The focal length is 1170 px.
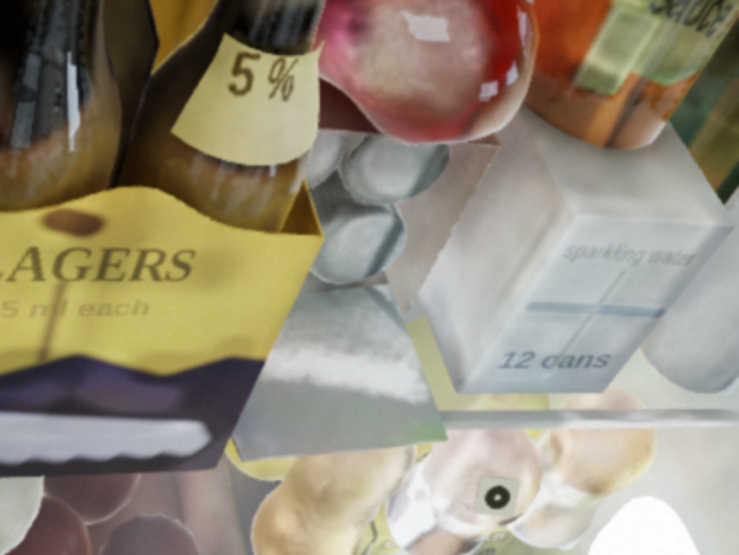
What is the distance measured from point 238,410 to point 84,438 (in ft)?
0.181

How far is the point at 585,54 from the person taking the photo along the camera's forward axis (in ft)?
1.518

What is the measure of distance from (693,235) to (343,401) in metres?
0.158

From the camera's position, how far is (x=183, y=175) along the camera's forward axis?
33.8 cm

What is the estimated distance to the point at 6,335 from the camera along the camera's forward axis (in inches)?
13.99

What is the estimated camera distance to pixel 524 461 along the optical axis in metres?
0.587

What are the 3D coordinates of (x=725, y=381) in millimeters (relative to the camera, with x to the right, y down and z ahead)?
(173, 50, 574)

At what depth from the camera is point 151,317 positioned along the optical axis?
0.367m

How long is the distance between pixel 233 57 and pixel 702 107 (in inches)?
11.72

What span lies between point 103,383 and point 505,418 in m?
0.201

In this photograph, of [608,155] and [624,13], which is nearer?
[624,13]

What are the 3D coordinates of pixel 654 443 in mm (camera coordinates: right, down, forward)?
(152, 89, 630)

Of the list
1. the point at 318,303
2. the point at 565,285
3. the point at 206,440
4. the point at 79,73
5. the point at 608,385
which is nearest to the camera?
the point at 79,73

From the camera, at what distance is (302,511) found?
0.576 meters

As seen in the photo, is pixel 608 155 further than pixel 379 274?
No

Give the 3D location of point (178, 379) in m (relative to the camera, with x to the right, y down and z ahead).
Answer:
(-0.065, 0.035, 0.396)

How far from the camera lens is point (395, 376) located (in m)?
0.500

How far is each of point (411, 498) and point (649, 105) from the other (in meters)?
0.257

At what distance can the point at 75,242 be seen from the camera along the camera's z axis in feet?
1.095

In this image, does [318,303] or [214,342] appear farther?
[318,303]

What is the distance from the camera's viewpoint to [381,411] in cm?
48.3

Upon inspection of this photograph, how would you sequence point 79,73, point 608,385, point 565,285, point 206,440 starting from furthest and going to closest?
1. point 608,385
2. point 565,285
3. point 206,440
4. point 79,73

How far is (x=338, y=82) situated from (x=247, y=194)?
10.0 centimetres
